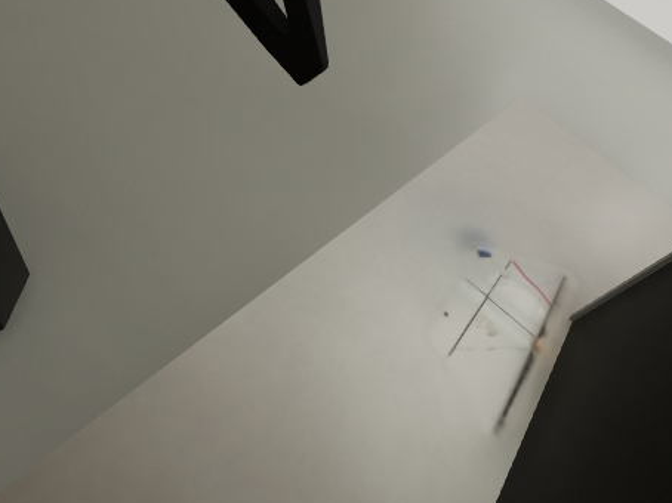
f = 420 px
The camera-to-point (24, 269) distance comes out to 63.2 cm.
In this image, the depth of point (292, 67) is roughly 12.7 cm.
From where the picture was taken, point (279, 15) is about 12.4 cm away.
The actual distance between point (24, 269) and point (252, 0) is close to 66.9 cm.
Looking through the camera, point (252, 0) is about 12.3 cm away.
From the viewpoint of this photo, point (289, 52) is 12.4 cm away.
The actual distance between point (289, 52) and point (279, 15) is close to 1.2 cm.
